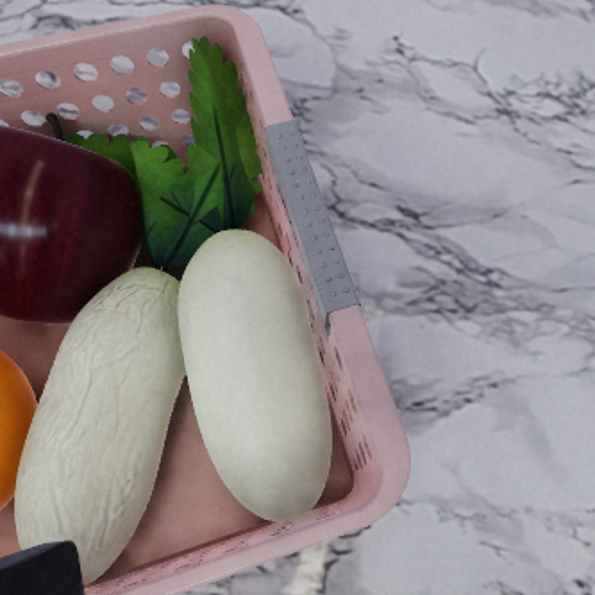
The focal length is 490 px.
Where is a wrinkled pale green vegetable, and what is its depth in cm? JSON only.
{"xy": [59, 492], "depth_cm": 17.7}
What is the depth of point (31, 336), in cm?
23.3
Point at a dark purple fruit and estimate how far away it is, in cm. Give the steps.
Pixel: (34, 192)
Edge pixels: (24, 130), (58, 324)
Span in the image = sqrt((58 - 24)^2 + (324 - 130)^2) = 197 px
Real span ≈ 7.6 cm
Distance = focal length * real span / span in the image = 490 * 7.6 / 197 = 18.9 cm
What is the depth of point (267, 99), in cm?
18.5
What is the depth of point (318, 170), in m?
0.28
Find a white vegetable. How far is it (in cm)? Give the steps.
Pixel: (243, 351)
Edge pixels: (178, 293), (293, 267)
Span in the image = sqrt((293 - 178)^2 + (293 - 267)^2) = 118 px
Real span ≈ 4.9 cm
Distance = focal length * real span / span in the image = 490 * 4.9 / 118 = 20.3 cm
